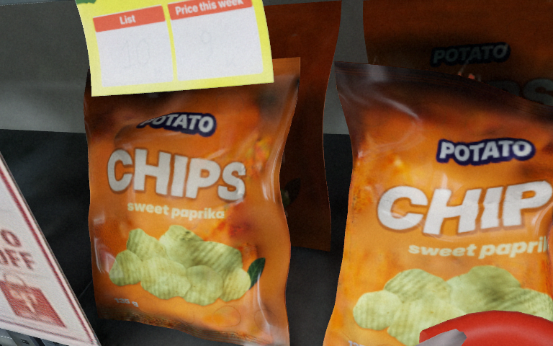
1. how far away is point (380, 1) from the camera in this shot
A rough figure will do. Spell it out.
fifty-six centimetres
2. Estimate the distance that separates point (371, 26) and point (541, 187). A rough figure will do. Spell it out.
twenty-six centimetres
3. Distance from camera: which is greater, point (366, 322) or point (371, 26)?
point (371, 26)
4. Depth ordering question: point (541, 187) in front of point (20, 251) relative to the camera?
yes
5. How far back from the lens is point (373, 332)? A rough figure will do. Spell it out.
forty-two centimetres
